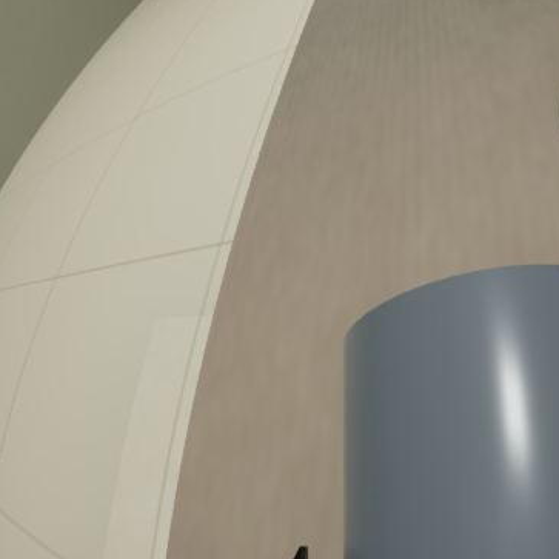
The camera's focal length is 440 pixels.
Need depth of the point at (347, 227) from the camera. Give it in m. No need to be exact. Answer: 0.25 metres
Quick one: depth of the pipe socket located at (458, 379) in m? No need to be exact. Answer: 0.08 metres
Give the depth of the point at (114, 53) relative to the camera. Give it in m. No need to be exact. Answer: 1.63 metres
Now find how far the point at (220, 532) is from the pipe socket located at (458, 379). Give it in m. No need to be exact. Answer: 0.17 metres
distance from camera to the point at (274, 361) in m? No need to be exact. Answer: 0.23 metres
